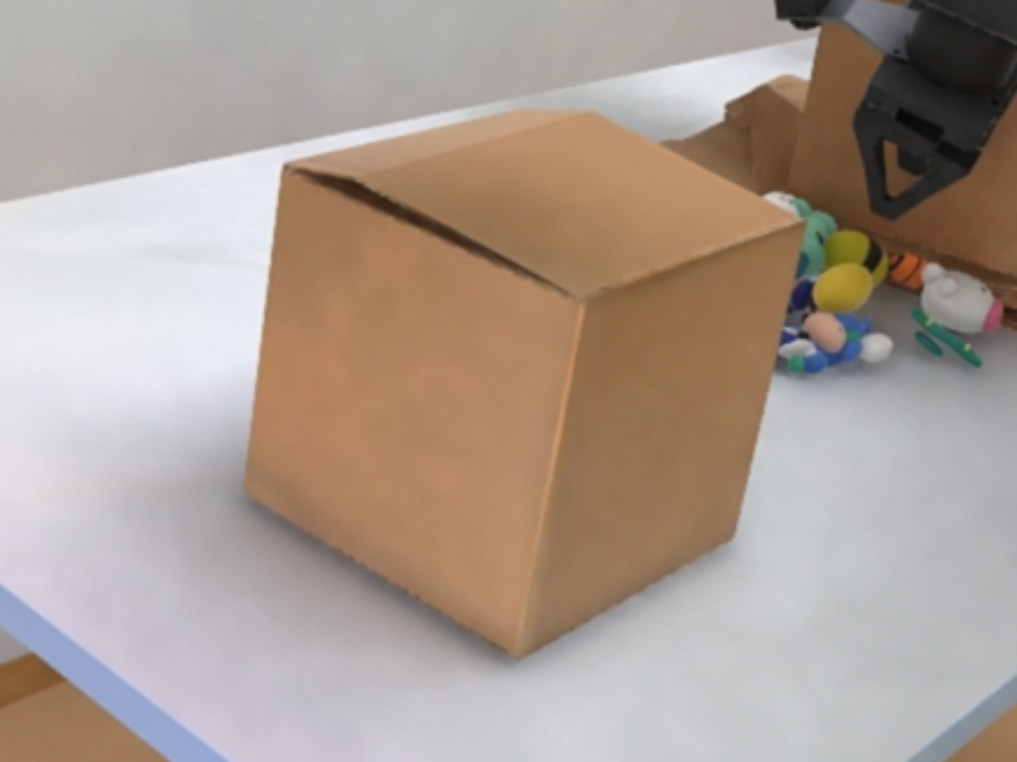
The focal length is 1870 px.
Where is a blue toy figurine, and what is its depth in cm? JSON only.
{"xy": [824, 340], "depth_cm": 100.4}
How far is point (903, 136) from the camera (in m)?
0.996
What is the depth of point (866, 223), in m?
1.164
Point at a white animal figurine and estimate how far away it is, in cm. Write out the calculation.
Location: (957, 295)
Edge pixels: (923, 287), (1000, 317)
Size in the image = sqrt((1000 - 923)^2 + (317 - 287)^2) = 83 px
True size ≈ 4.5 cm
Distance = focal length * true size / size in the image = 1870 * 4.5 / 83 = 101.4 cm
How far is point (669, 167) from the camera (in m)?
0.786
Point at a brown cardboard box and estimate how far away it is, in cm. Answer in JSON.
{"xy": [438, 368], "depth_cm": 70.9}
